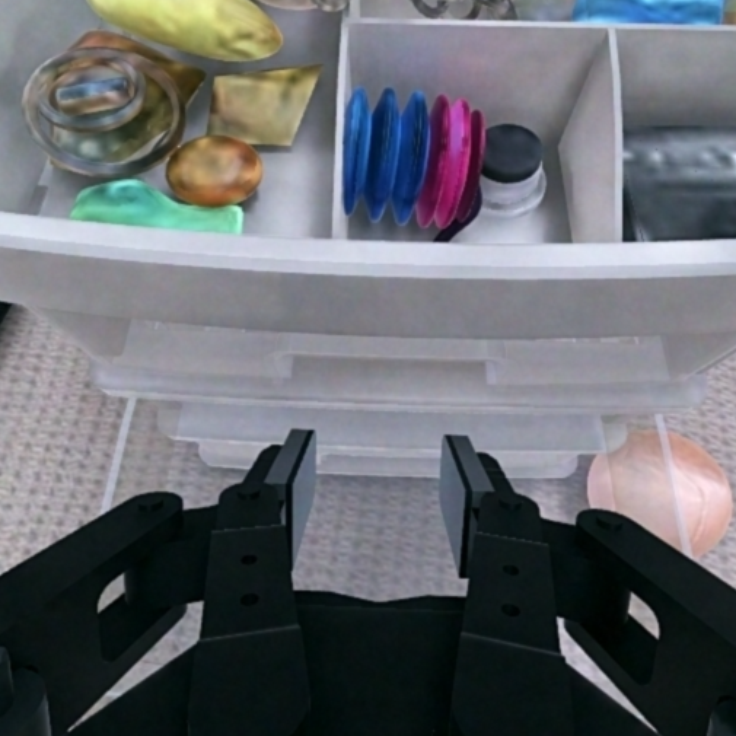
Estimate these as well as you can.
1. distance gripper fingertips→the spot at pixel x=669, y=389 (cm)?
10.3cm.
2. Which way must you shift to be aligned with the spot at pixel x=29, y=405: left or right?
Left.
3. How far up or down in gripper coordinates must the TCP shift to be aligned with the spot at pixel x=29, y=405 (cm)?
Down by 3.4cm.
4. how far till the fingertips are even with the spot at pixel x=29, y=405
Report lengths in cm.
15.7cm.
